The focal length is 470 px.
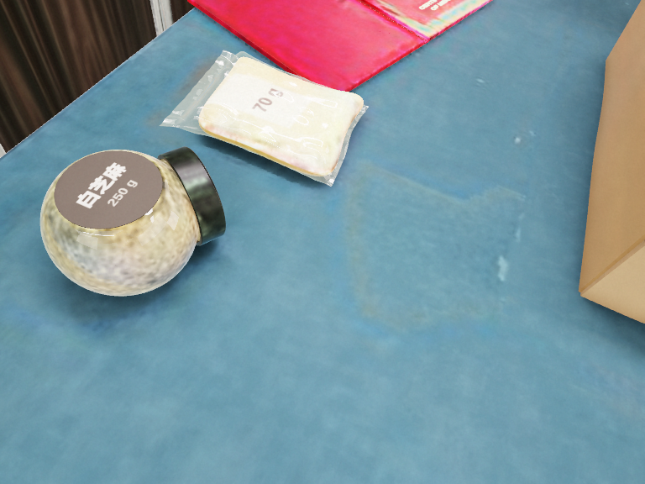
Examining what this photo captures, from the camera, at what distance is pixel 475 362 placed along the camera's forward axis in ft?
1.073

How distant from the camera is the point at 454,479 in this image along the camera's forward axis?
0.930ft

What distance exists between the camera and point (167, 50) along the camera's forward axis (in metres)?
0.475

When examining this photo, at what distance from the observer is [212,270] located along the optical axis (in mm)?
343

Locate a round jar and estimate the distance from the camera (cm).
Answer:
[148, 236], 27.6 cm

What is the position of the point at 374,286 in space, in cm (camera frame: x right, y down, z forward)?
(3.9, 3.3, 35.2)

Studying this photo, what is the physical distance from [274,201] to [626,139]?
301 mm

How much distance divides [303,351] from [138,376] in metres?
0.105

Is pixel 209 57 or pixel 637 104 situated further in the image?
pixel 209 57

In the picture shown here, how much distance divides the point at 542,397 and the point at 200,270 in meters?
0.253

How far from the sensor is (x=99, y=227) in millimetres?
266

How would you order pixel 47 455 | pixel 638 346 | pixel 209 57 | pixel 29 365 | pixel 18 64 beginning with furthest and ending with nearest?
pixel 18 64 → pixel 209 57 → pixel 638 346 → pixel 29 365 → pixel 47 455

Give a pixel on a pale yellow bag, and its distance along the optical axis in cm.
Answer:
[258,123], 39.1 cm

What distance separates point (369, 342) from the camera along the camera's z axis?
1.070 feet

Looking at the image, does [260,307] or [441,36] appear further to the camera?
[441,36]

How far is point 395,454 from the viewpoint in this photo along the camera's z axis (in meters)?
0.287

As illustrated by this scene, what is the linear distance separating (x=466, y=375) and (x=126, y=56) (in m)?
0.934

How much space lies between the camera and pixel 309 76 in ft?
1.538

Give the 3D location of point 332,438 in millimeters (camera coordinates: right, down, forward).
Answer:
(6, 120, 288)
